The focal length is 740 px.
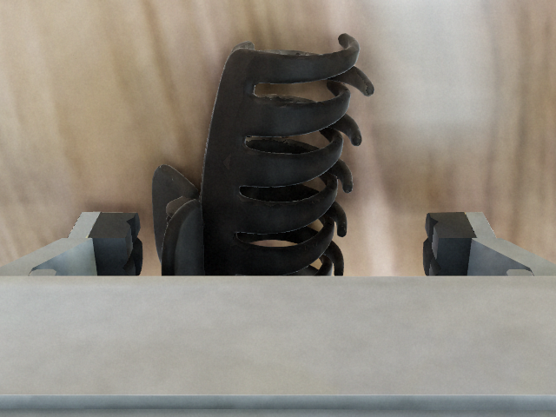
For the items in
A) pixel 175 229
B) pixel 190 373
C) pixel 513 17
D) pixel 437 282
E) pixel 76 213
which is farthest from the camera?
pixel 76 213

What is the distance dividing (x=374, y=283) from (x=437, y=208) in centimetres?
7.8

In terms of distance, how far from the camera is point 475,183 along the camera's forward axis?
214mm

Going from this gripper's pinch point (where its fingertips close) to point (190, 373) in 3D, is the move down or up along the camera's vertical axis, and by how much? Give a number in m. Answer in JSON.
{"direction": "down", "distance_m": 0.021}

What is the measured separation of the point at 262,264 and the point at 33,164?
7.5cm

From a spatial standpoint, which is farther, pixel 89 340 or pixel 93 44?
pixel 93 44

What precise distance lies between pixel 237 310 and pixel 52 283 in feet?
0.13

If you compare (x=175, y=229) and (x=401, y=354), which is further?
(x=175, y=229)

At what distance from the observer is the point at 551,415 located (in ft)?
0.38

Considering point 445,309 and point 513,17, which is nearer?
point 445,309

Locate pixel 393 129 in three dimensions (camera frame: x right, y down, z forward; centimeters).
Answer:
(3.2, -2.2, 20.7)

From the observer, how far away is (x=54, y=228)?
0.22 m

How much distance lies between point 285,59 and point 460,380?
8.4 cm

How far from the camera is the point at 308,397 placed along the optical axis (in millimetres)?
118

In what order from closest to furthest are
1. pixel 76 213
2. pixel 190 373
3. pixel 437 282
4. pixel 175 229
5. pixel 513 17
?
pixel 190 373
pixel 437 282
pixel 175 229
pixel 513 17
pixel 76 213

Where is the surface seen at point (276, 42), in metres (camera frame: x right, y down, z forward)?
(0.000, -0.044, 0.196)

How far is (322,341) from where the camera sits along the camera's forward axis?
0.425ft

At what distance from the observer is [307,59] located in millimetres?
169

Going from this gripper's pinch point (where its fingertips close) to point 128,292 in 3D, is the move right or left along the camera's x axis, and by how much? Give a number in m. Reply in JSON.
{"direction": "left", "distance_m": 0.030}

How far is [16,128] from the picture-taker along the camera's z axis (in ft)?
0.68

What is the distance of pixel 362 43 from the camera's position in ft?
0.64

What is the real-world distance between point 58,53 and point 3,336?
0.09 metres

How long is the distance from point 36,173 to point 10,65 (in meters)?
0.03

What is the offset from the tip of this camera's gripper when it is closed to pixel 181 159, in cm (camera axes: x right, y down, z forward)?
(-2.9, -2.1, 0.7)

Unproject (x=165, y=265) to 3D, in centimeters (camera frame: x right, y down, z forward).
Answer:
(-2.6, 1.3, 17.1)

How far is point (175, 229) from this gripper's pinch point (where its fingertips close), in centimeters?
4.0

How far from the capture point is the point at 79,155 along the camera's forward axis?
8.24 inches
